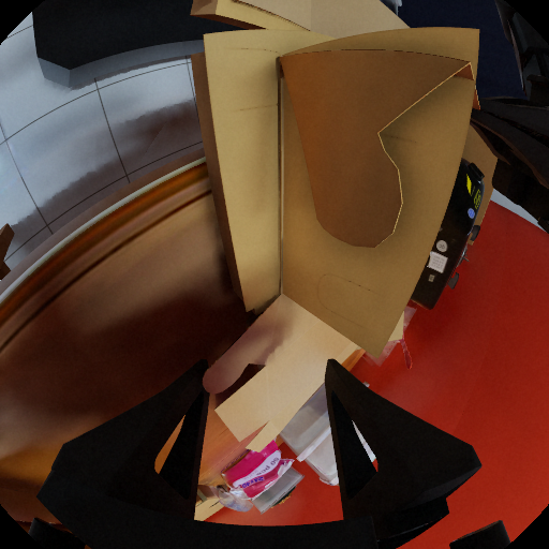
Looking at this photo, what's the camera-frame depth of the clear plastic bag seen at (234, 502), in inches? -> Around 10.6 inches
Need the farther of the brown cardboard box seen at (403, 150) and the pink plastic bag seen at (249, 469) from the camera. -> The pink plastic bag
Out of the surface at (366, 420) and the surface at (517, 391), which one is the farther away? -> The surface at (517, 391)
